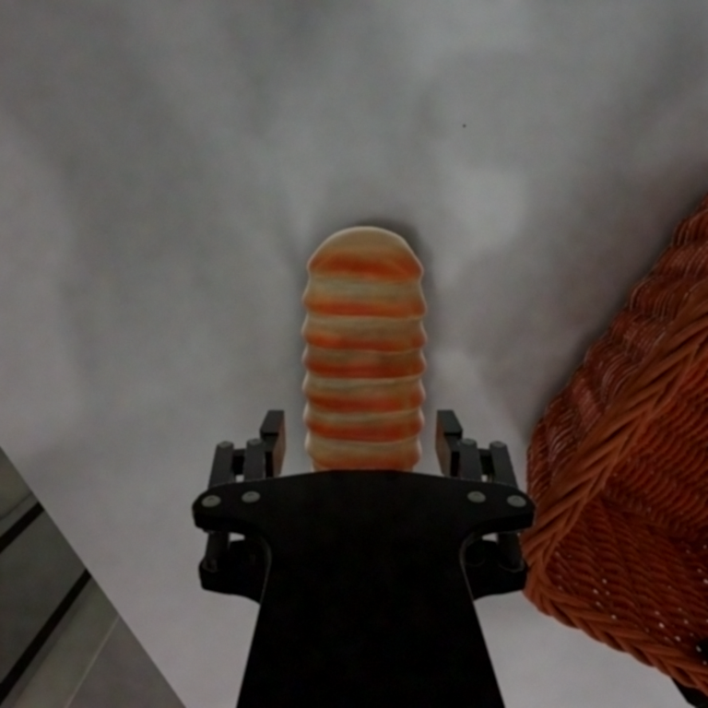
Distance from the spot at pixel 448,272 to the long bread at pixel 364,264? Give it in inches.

2.5 inches

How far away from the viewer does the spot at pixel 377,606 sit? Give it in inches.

3.8 inches

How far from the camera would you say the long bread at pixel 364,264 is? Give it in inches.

8.9 inches

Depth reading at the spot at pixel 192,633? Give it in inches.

13.4 inches

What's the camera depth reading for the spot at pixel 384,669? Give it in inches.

3.3 inches

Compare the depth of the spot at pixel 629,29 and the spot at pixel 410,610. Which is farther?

The spot at pixel 629,29

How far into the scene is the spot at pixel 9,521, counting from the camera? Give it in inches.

15.7 inches

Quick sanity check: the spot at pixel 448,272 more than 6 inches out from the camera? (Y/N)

Y

